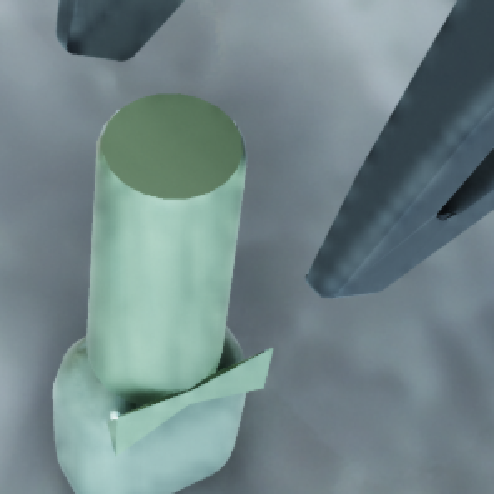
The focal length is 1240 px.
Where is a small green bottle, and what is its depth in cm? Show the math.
Location: (123, 454)
Endpoints: (55, 429), (241, 416)
Size in the image = √((241 − 55)² + (429 − 416)²) = 186 px
Real size ≈ 3.0 cm
Depth = focal length × real size / size in the image = 1240 × 3.0 / 186 = 20.0 cm
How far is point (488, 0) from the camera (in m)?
0.11
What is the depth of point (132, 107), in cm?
15.5
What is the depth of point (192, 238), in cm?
15.3
